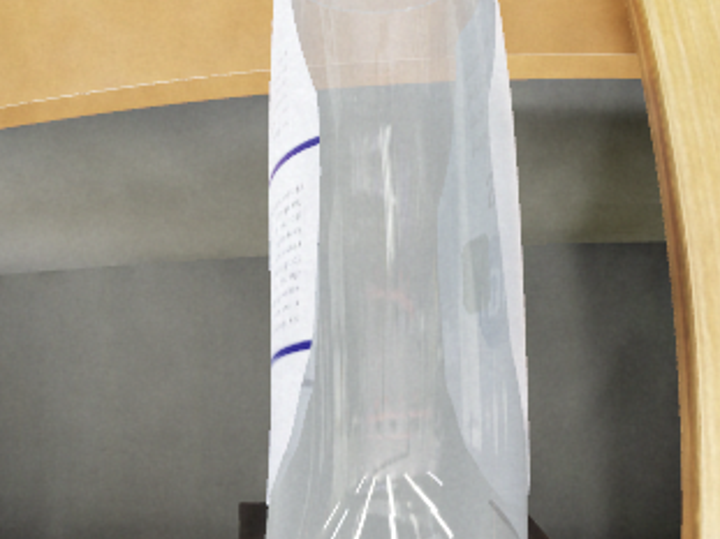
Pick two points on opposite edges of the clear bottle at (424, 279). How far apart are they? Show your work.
Physical size ≈ 4.5 cm
Endpoints: (271, 279), (522, 280)
Apparent size = √((522 − 271)² + (280 − 279)²) = 251 px
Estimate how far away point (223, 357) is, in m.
0.53
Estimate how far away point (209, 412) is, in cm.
52.8
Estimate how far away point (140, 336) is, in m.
0.55
